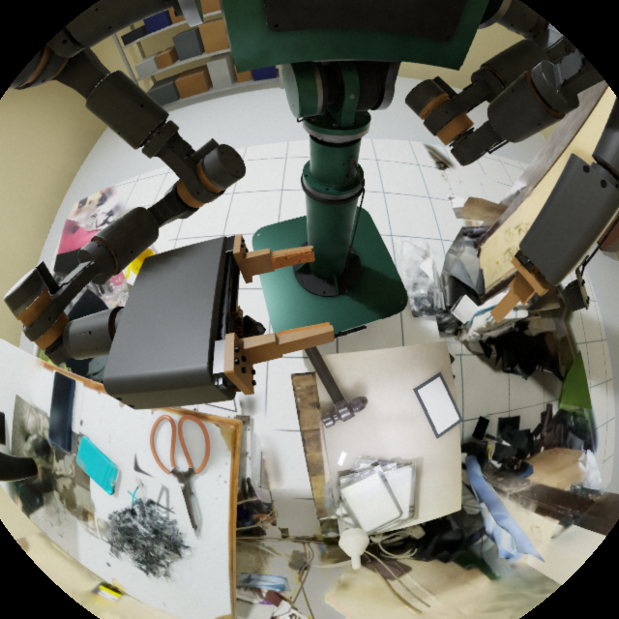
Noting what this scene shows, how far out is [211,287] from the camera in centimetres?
17.2

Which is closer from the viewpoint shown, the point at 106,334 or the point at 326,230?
the point at 106,334

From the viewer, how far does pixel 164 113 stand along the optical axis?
0.814 feet

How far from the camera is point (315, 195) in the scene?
0.51 metres

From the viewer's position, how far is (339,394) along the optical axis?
0.42 meters

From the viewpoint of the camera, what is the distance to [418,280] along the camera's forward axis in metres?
1.12

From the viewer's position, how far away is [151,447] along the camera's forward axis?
0.31 m

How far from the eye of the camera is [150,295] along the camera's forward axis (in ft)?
0.58

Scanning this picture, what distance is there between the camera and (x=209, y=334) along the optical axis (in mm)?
147

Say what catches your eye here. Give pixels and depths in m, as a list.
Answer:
- grey ball peen hammer (354,404): 0.411 m
- orange handled scissors (187,479): 0.296 m
- teal card holder (99,472): 0.283 m
- rectangular panel (428,397): 0.432 m

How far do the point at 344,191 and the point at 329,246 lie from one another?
0.21m

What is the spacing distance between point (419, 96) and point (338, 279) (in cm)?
67.5

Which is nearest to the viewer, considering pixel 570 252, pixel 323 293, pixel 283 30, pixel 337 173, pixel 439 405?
pixel 570 252

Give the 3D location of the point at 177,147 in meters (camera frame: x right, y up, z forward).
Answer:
(-0.193, 0.237, 0.290)

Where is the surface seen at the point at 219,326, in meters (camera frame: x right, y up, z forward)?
(-0.059, -0.011, 0.161)

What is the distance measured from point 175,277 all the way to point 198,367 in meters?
0.09

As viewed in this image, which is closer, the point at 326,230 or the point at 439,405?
the point at 439,405

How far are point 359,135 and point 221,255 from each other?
13.50 inches
